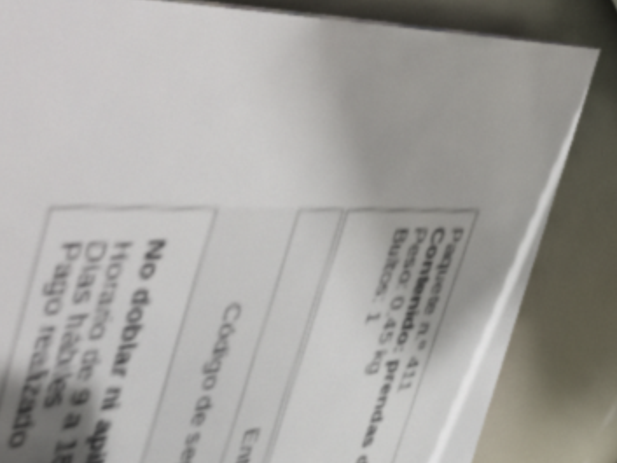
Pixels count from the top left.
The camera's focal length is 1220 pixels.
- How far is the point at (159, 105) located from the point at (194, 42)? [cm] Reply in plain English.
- In the real scene, the point at (159, 105) and the point at (194, 42) are separated by 0.7 centimeters, point to point.
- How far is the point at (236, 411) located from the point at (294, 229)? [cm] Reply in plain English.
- In the real scene, the point at (236, 411) and the point at (294, 229) are separated by 2.6 centimeters, point to point.
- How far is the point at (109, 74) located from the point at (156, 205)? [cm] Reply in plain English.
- In the real scene, the point at (109, 74) and the point at (156, 205) are separated by 1.8 centimeters, point to point.
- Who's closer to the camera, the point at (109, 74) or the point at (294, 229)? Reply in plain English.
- Of the point at (109, 74) and the point at (294, 229), the camera is closer to the point at (109, 74).
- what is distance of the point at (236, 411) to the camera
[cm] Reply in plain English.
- From the lens, the point at (236, 411) is about 15.9 centimeters away.
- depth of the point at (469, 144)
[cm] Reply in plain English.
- The camera depth at the point at (469, 144) is 17.2 centimeters.
